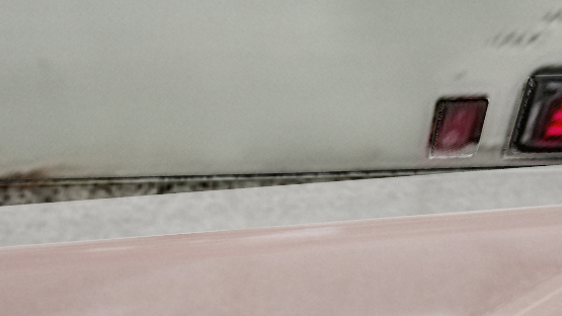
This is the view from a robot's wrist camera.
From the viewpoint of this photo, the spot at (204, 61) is 22.0cm away.
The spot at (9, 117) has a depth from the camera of 23.5cm.
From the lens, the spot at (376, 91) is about 22.8cm away.
